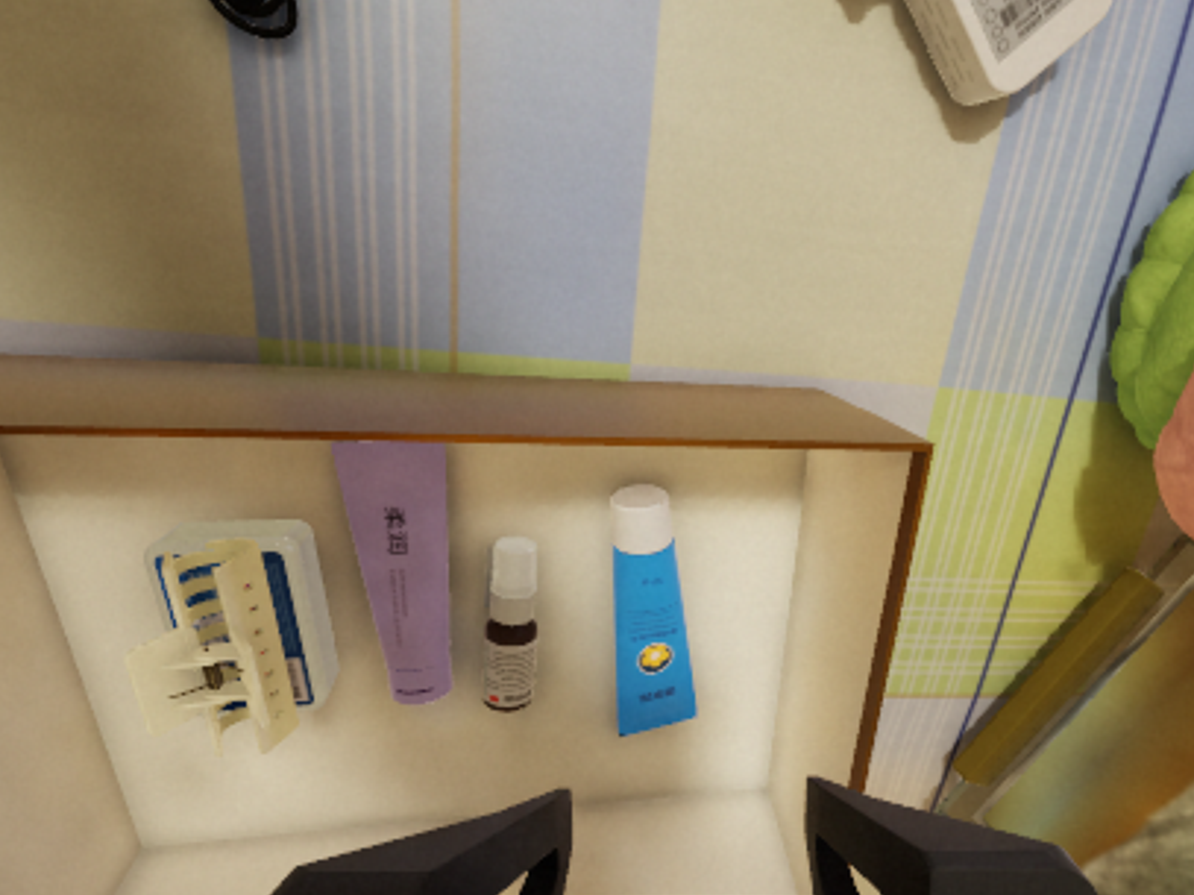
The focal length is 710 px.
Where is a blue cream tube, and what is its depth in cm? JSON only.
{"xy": [649, 582], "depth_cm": 32.9}
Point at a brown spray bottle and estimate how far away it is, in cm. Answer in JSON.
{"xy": [503, 647], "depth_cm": 33.1}
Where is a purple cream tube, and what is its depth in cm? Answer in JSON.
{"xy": [415, 632], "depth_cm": 31.8}
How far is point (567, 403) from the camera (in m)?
0.251
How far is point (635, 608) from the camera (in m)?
0.338
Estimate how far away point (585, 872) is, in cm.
36.5
